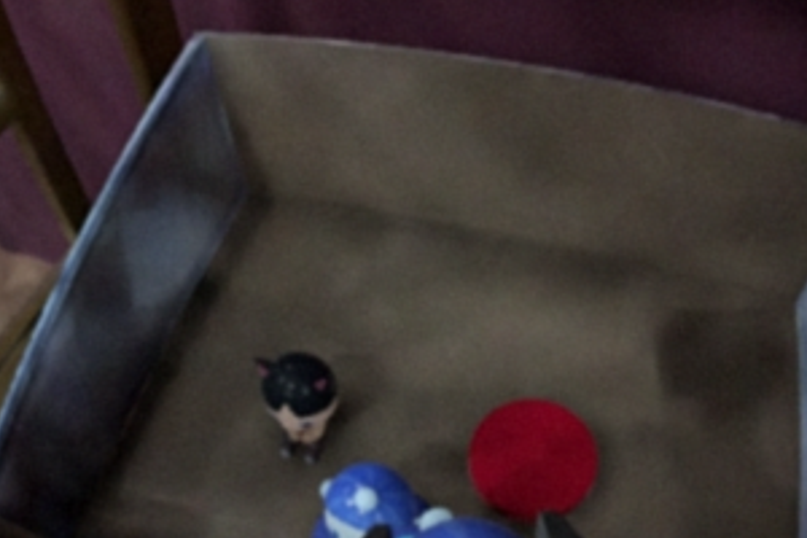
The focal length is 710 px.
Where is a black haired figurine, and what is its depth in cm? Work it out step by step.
Location: (283, 377)
Edge pixels: (272, 412), (336, 399)
Size in the image = √((336 − 272)² + (412 − 399)²) = 65 px
Actual size ≈ 2.1 cm
Distance from the camera = focal length × actual size / size in the image = 710 × 2.1 / 65 = 22.9 cm
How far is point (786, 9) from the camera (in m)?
0.213
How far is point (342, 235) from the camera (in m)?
0.308
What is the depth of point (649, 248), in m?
0.283
